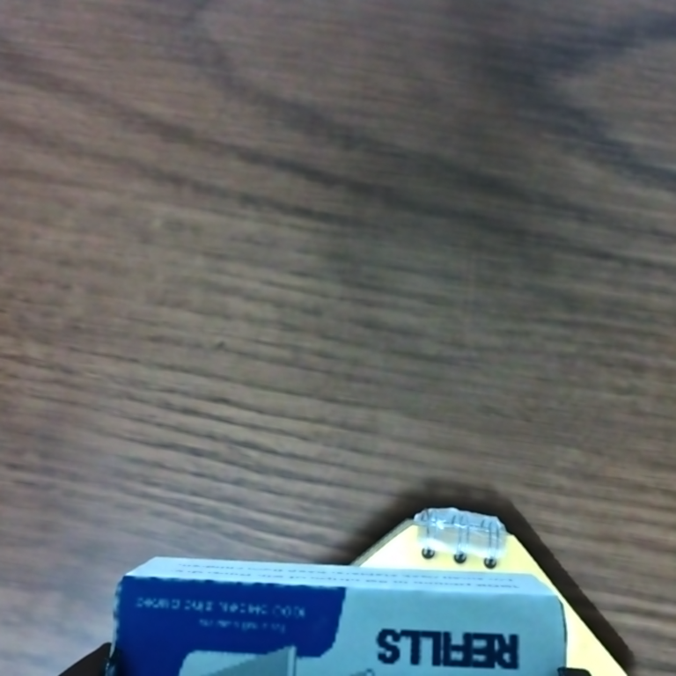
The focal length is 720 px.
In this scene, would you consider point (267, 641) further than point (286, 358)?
No

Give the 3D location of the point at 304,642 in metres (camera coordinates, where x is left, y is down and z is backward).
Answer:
(0.004, 0.035, -0.083)

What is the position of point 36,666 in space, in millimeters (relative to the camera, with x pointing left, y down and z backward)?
(87, 95, -206)

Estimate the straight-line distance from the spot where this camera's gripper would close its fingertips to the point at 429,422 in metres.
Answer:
0.130

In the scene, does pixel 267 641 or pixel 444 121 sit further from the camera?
pixel 444 121

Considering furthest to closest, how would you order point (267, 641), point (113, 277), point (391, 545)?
point (113, 277) → point (391, 545) → point (267, 641)

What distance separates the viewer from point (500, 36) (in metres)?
0.230

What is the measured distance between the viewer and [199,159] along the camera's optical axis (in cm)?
22.4

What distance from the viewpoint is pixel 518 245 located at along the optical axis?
0.222 m

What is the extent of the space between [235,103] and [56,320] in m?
0.088

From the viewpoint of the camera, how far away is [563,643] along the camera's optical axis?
0.083 metres

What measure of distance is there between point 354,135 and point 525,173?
5.5cm

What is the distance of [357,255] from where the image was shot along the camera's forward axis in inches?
8.72

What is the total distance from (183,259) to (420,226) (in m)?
0.074

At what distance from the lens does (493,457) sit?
21.5cm

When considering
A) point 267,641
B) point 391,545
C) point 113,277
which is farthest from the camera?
point 113,277

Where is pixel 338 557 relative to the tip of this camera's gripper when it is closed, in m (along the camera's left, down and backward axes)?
(0.000, 0.019, -0.121)

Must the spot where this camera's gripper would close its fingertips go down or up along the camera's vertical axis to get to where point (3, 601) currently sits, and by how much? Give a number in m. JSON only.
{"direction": "down", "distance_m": 0.031}

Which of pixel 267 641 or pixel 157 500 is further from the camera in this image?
pixel 157 500

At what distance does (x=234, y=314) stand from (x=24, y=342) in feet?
0.210

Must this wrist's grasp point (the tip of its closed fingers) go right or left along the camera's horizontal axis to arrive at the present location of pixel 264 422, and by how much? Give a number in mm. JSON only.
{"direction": "left", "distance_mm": 22}

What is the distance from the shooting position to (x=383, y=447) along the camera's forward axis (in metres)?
0.215

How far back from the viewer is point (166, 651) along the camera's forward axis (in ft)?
0.272

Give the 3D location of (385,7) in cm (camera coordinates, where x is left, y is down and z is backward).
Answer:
(-1.5, -10.7, -23.1)

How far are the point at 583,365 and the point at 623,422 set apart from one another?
0.021m

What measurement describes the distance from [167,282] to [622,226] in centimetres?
14.2

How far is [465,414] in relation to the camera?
0.216m
